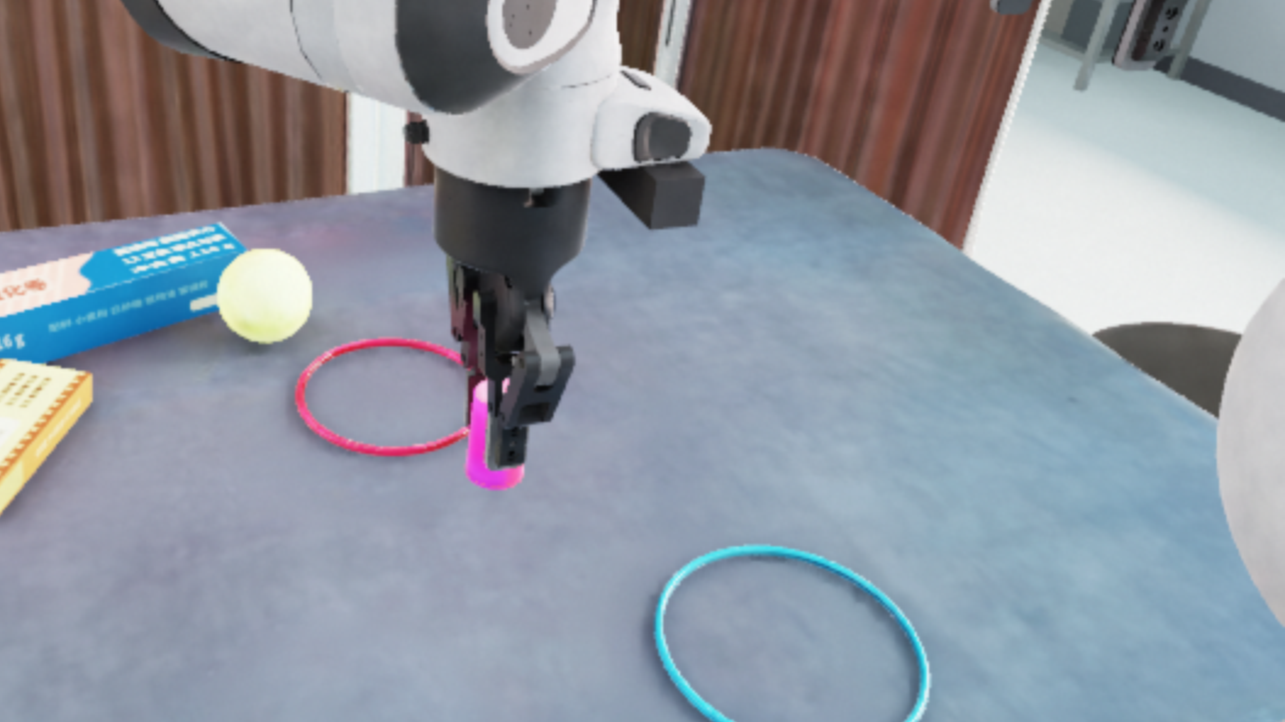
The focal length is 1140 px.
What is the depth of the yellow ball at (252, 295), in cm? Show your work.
True size ≈ 6.5 cm
Edges: (217, 295), (312, 295)
Size in the image = 312 - 217 = 95 px
Depth = focal length * true size / size in the image = 1140 * 6.5 / 95 = 78.0 cm
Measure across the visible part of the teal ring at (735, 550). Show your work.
True size ≈ 14.5 cm
Edges: (663, 588), (920, 716)
Size in the image = sqrt((920 - 663)^2 + (716 - 588)^2) = 287 px
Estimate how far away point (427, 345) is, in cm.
82.4
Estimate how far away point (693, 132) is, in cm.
52.8
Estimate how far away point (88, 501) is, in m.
0.667
